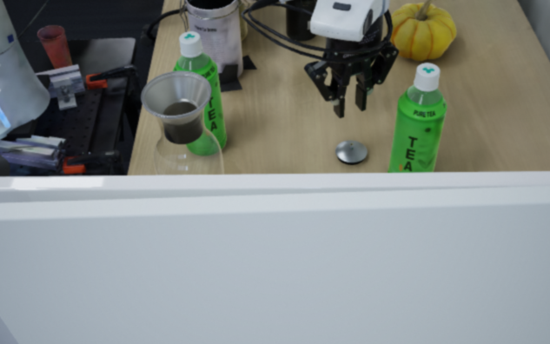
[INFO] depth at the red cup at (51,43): 127.2 cm.
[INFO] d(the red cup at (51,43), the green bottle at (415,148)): 80.9 cm.
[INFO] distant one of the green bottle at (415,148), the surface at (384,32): The surface at (384,32).
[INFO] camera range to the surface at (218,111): 95.1 cm.
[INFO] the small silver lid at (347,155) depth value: 97.5 cm.
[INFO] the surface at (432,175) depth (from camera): 36.9 cm.
